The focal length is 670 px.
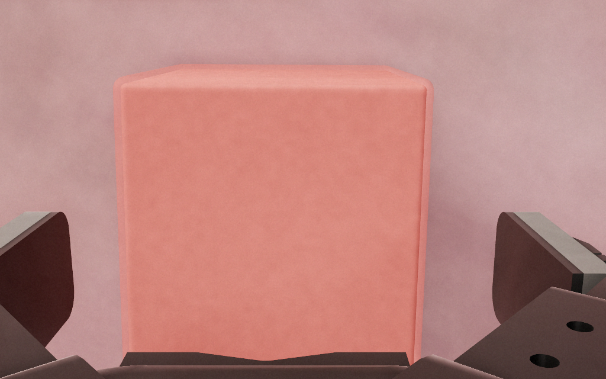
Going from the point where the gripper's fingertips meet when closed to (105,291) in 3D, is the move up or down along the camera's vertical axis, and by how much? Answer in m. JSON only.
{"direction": "down", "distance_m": 0.023}

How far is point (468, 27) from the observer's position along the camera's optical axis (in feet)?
0.688

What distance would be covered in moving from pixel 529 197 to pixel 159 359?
17.6cm

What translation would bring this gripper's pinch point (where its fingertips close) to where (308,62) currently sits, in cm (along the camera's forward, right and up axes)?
(7.2, 0.6, 5.3)

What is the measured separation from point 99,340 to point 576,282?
0.181 m

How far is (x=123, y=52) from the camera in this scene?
8.32 inches

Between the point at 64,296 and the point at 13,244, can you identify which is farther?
the point at 64,296

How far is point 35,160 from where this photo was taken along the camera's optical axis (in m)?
0.219

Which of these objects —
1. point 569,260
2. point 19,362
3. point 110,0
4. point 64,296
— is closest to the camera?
point 19,362

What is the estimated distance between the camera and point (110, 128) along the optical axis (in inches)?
8.53

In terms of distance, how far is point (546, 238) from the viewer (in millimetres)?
111

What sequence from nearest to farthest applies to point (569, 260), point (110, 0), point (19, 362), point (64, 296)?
1. point (19, 362)
2. point (569, 260)
3. point (64, 296)
4. point (110, 0)

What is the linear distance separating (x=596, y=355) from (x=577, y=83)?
0.174 m

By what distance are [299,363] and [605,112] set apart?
0.180 m

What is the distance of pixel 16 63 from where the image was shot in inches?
8.35

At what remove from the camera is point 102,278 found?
0.749ft

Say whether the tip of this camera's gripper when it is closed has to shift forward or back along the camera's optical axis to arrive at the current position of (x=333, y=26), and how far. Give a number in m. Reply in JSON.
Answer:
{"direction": "forward", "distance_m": 0.070}

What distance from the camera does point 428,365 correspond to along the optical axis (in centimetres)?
5.2

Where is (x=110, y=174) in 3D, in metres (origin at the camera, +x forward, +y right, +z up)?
(0.220, -0.064, 0.005)

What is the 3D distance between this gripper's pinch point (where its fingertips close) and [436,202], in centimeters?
9.6

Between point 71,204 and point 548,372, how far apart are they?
0.635 ft

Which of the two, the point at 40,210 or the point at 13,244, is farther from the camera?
the point at 40,210

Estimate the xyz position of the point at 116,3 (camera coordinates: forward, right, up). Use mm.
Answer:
(208, -58, 58)

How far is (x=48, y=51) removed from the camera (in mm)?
211

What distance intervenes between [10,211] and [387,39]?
136 mm

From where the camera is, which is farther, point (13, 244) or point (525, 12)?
point (525, 12)

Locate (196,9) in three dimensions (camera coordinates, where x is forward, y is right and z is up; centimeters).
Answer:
(20.8, -3.3, 5.6)
